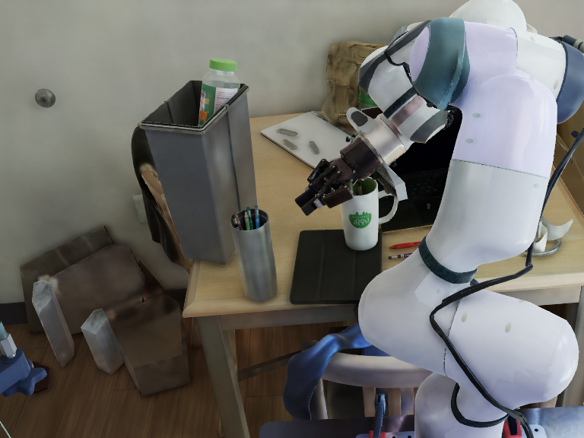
**As seen in the photo, which lies farther from the camera: the point at (303, 391) or the metal tumbler seen at (256, 271)?**
the metal tumbler seen at (256, 271)

**Less than 1.3 metres between the lens and the point at (249, 397)?**
nope

**From the camera, how far is the point at (209, 21)?**
around 2.07 metres

**Range to the grey trash bin seen at (223, 171)?**
around 1.53 metres

